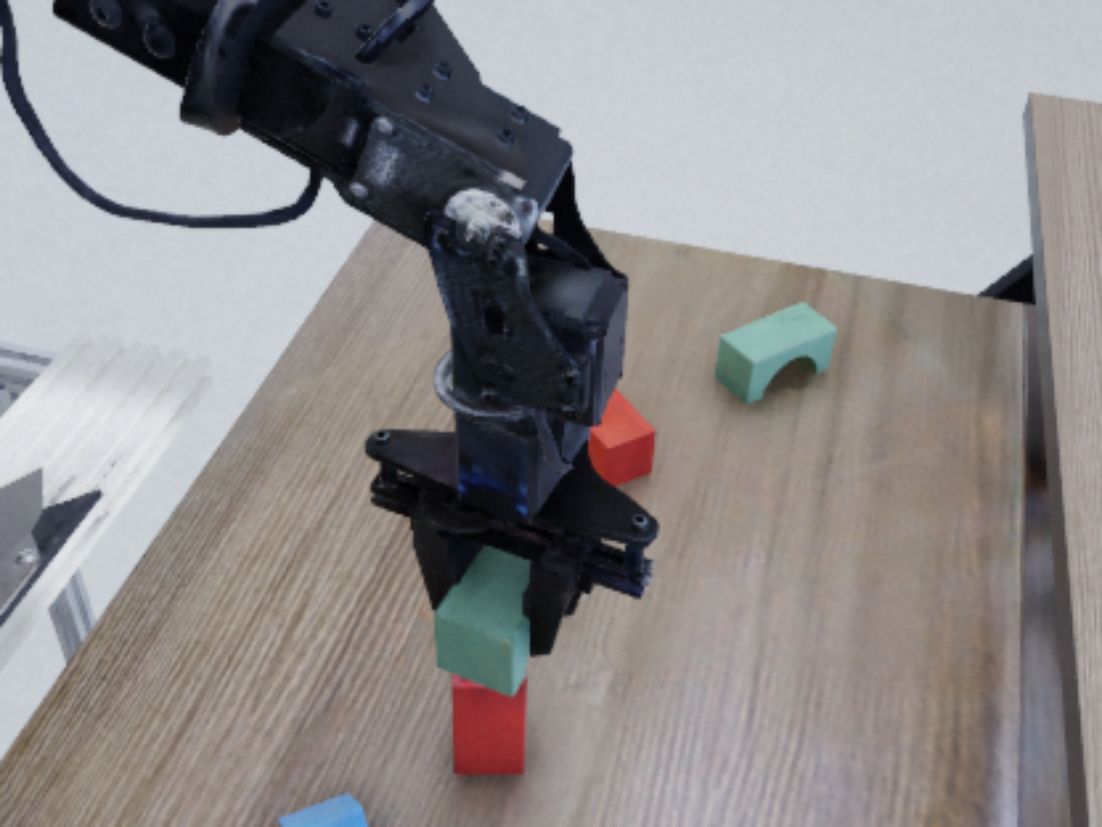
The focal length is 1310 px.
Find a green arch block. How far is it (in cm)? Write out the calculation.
Location: (480, 626)
Edge pixels: (434, 621), (529, 621)
Apparent size = 529 - 434 = 95 px
Real size: about 3.2 cm
Depth = focal length * real size / apparent size = 1310 * 3.2 / 95 = 44.1 cm
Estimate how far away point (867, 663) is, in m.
0.587
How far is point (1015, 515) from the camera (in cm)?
66.1
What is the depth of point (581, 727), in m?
0.555
